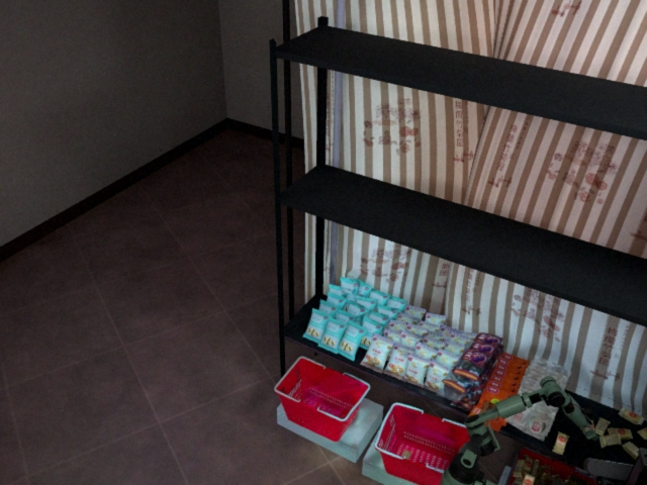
1. Estimate the distance between the camera and the teal snack pack at x=350, y=298.
(a) 11.19m
(b) 5.86m
(c) 1.60m
(d) 3.06m
d
2. I want the one farther from the camera, pixel x=503, y=102 or pixel x=348, y=198.
(a) pixel x=348, y=198
(b) pixel x=503, y=102
a
3. State how much farther from the camera the empty red basket at x=439, y=426 is than pixel x=514, y=108.
(a) 0.44m
(b) 0.86m
(c) 0.23m
b
4. In this picture, how far from the camera is the white bag at x=421, y=364?
(a) 3.79m
(b) 2.69m
b
5. distance from camera to pixel x=578, y=461?
(a) 1.70m
(b) 2.44m
b
6. Please verify whether the lens is less than 2m from pixel x=435, y=318.
(a) No
(b) Yes
a
